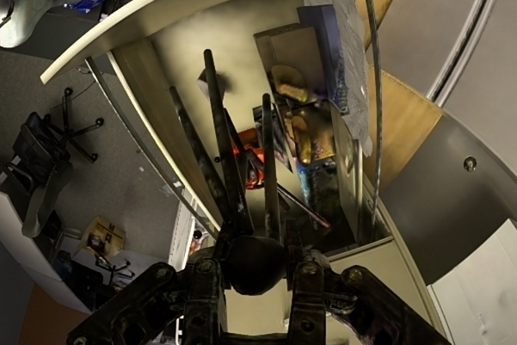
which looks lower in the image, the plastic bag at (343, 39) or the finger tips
The finger tips.
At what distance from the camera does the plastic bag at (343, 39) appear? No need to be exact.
About 26cm.
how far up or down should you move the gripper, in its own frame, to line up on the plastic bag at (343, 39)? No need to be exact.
Up: 15cm.
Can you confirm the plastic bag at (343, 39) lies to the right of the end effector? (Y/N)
Y
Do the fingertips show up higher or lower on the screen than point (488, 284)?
Higher.
